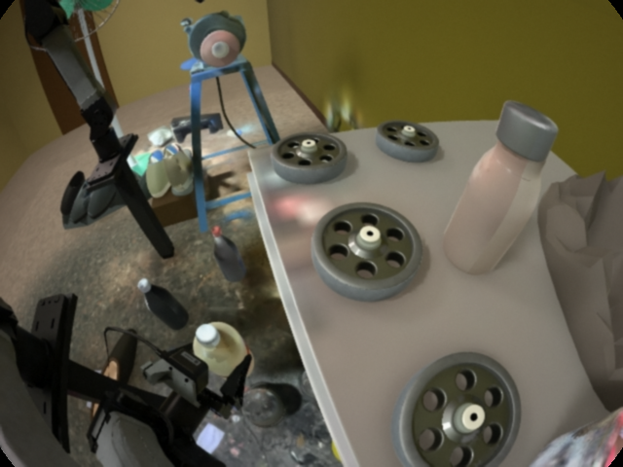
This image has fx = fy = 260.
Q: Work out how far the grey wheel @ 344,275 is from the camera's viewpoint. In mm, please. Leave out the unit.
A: 109
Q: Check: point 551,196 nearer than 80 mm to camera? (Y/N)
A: N
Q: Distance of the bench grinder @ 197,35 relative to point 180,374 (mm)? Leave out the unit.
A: 669
